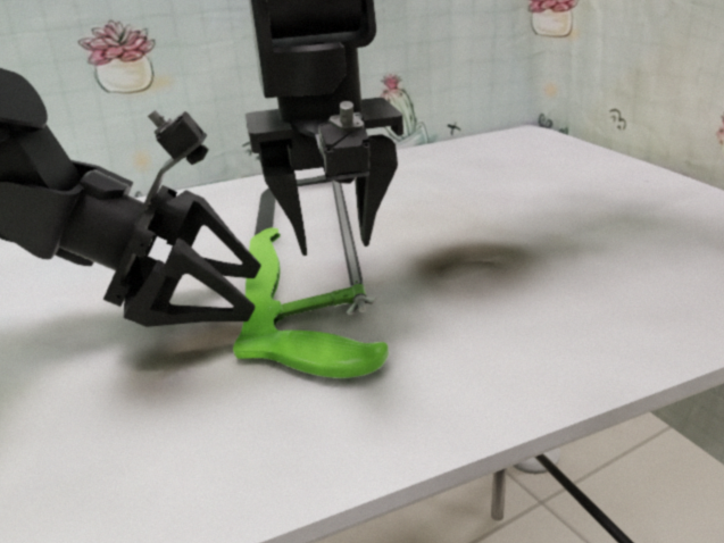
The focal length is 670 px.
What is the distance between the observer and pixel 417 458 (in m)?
0.394

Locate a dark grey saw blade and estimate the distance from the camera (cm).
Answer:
(339, 200), 76.6 cm

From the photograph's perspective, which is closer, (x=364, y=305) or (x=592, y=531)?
(x=364, y=305)

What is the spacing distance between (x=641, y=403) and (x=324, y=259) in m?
0.322

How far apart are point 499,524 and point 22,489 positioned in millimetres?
1057

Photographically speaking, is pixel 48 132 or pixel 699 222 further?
pixel 699 222

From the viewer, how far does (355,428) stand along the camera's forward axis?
421mm

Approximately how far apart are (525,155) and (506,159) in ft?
0.108

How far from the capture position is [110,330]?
55.2cm

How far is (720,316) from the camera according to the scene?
511mm

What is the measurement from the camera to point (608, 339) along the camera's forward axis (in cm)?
49.3

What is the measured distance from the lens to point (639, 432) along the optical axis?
58.14 inches

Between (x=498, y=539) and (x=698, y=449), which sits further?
(x=698, y=449)

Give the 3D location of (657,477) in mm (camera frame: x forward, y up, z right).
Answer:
(1353, -420, 602)

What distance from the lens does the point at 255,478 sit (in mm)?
388

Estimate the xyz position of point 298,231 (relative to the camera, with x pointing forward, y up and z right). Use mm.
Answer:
(474, 29, -45)

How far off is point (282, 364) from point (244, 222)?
0.295 m

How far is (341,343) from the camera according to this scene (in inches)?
18.71
